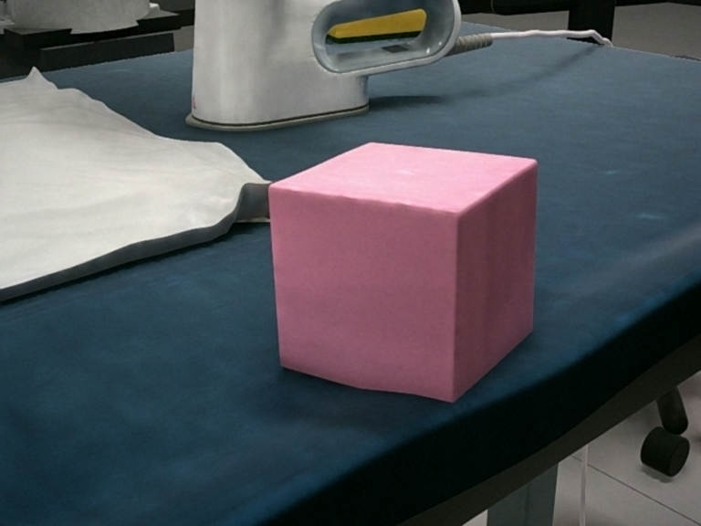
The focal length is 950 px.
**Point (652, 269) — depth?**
40.5 cm.

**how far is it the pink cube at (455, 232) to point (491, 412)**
6.9 cm.

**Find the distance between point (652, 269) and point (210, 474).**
21.9 cm.

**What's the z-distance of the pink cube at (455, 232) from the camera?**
28.8 cm.

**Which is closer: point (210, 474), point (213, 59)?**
Point (210, 474).

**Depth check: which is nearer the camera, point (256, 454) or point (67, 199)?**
Point (256, 454).

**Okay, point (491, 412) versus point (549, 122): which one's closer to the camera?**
Point (491, 412).

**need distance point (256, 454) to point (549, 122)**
42.2 cm.

